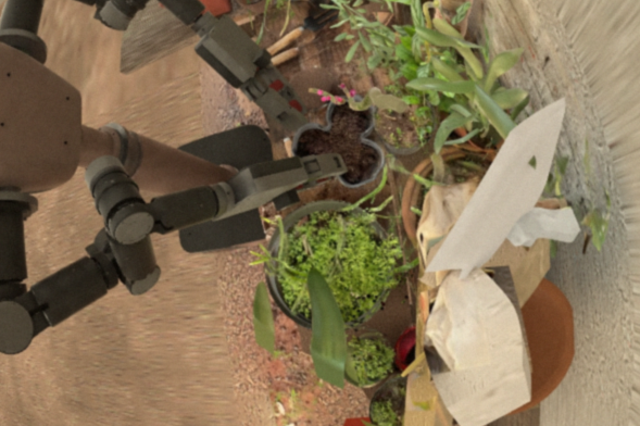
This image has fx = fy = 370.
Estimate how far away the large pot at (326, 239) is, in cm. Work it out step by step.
True size ≈ 26.6 cm
Edge pixels: (312, 202), (364, 322)
Size in pixels = √((364 − 312)² + (322 − 202)²) = 131 px
Distance from the camera = focal length × true size / size in pixels = 370 × 26.6 / 131 = 75.1 cm
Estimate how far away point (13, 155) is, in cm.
50.0
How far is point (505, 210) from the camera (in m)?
0.35
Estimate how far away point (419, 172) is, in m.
0.70
